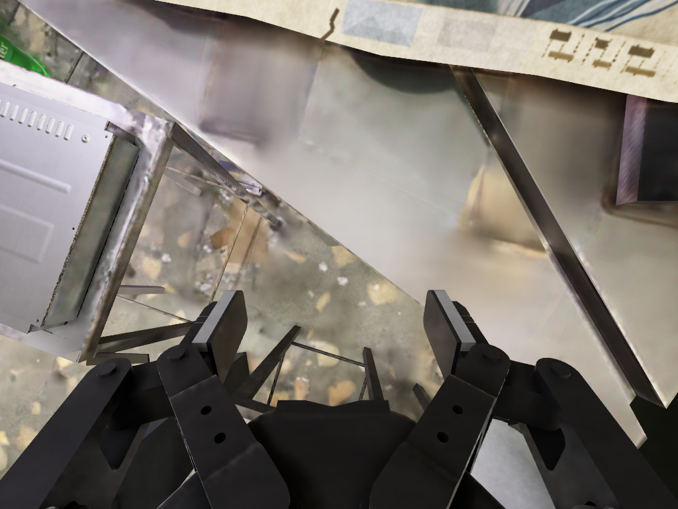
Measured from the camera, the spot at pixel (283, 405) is 8.2 cm away.
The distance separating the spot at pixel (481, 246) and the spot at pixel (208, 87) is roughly 24.0 cm.
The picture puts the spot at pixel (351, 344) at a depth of 103.9 cm.
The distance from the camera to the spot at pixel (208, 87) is 22.9 cm.
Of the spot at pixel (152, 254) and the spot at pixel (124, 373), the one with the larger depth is the spot at pixel (152, 254).
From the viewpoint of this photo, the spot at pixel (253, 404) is 47.7 cm away.
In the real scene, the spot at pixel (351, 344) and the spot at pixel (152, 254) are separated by 78.3 cm, point to point.
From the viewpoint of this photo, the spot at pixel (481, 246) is 21.9 cm away.
